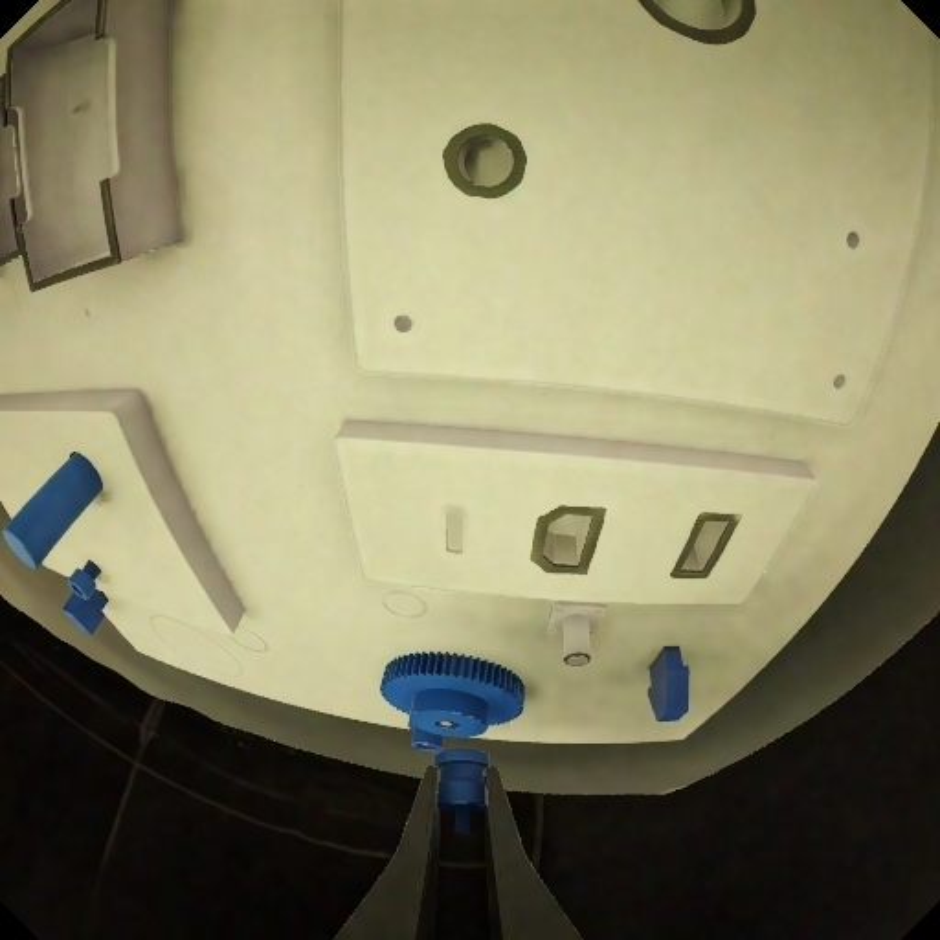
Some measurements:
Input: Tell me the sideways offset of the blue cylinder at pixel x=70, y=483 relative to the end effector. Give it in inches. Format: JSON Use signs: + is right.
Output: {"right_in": -4.7}
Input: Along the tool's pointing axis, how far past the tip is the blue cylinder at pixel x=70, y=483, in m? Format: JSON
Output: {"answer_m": 0.018}
